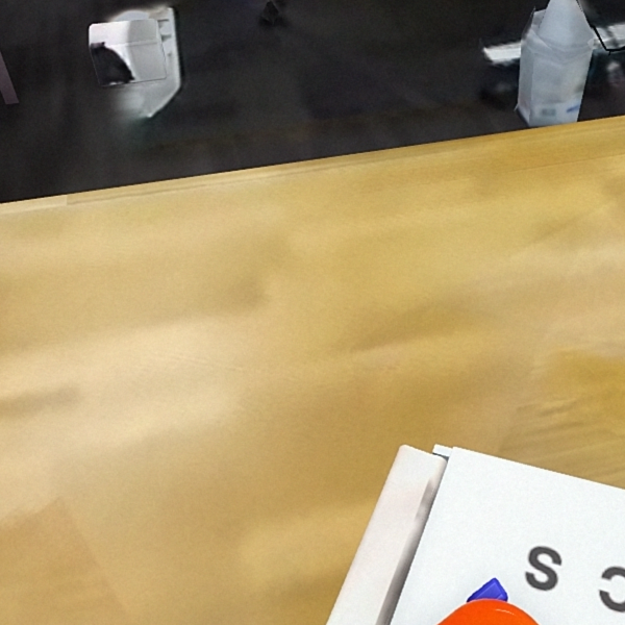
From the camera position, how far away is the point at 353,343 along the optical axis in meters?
0.355

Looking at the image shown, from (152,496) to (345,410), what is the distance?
0.274 ft

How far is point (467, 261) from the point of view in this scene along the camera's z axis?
15.40 inches

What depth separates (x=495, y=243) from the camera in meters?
0.401

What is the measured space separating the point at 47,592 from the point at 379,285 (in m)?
0.197

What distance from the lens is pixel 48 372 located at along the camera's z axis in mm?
355

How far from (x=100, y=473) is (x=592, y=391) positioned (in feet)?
0.669

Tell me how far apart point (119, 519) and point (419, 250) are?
0.644 feet

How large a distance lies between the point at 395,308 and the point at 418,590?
0.229m

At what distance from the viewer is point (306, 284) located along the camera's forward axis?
15.21 inches

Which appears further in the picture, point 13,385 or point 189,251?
point 189,251

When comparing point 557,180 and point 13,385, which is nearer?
point 13,385

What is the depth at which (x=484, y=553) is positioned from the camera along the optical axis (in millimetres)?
153

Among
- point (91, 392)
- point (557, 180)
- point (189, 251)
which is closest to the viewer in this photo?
point (91, 392)

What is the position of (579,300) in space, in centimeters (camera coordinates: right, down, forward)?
(12.7, -0.6, 36.5)

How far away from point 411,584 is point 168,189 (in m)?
0.341

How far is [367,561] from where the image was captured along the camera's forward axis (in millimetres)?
152

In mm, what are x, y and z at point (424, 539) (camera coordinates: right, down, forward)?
(23, 47, 157)

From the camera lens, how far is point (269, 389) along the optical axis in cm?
33.8

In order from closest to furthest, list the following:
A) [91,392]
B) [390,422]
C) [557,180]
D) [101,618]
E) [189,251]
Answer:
1. [101,618]
2. [390,422]
3. [91,392]
4. [189,251]
5. [557,180]

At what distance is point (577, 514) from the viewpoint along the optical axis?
0.159 meters

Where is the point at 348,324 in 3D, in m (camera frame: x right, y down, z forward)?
(0.017, 0.006, 0.364)
